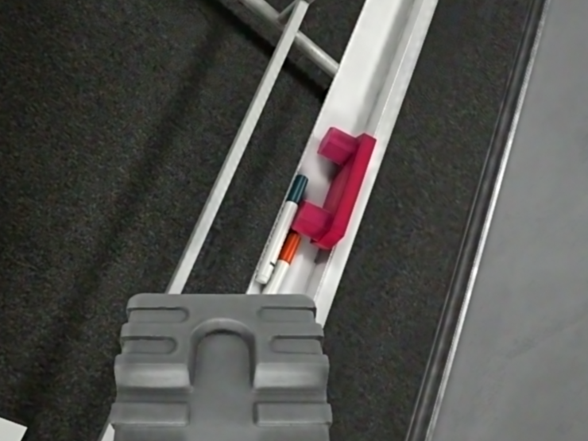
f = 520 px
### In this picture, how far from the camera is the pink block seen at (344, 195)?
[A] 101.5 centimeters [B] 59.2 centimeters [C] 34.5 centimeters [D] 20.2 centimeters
B

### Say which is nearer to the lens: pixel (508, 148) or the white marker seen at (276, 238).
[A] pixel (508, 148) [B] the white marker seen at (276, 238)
A

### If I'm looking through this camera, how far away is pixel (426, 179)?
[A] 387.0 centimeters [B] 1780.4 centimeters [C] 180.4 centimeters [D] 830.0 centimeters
C

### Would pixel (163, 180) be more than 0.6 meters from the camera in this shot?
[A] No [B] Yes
B

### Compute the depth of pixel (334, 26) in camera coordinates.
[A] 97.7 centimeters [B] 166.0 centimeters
B

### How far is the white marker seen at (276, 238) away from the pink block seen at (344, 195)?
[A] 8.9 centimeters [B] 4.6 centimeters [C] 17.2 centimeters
A

